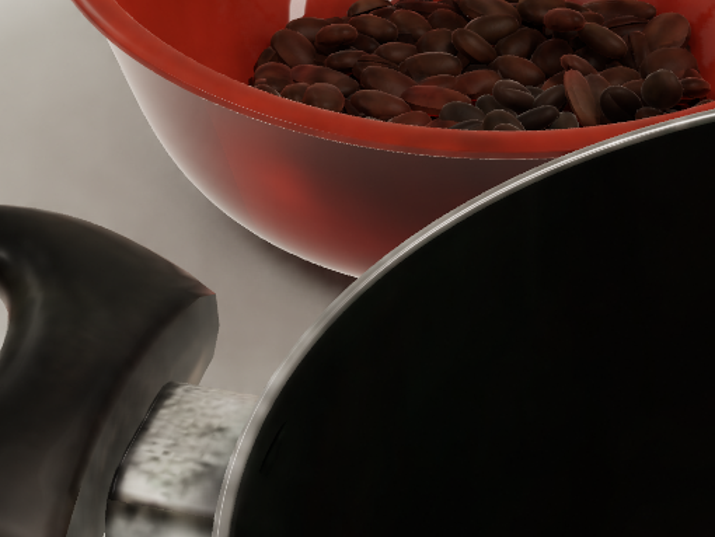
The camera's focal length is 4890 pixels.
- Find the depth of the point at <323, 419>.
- 71.4 cm.
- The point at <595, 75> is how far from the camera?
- 93.4 cm.
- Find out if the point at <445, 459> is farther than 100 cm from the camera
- No.
